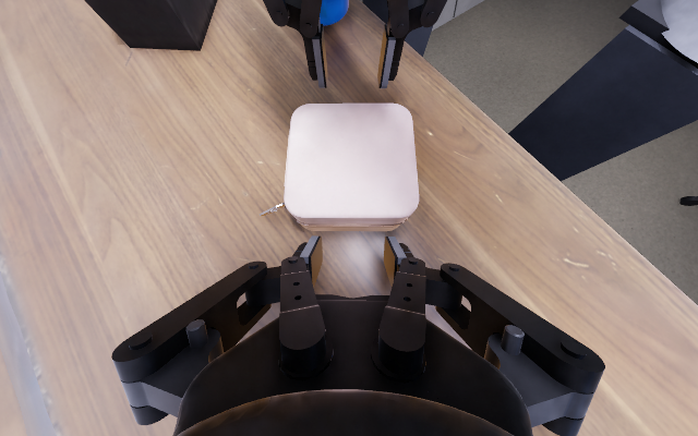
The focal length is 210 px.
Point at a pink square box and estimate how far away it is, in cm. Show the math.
Location: (353, 167)
Endpoints: (285, 167), (416, 167)
Span in the image = 416 − 285 = 131 px
Actual span ≈ 9.6 cm
Distance from the camera = focal length × actual span ÷ span in the image = 210 × 9.6 ÷ 131 = 15.4 cm
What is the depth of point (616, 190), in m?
1.13
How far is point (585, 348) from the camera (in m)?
0.06
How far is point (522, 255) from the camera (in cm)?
19.0
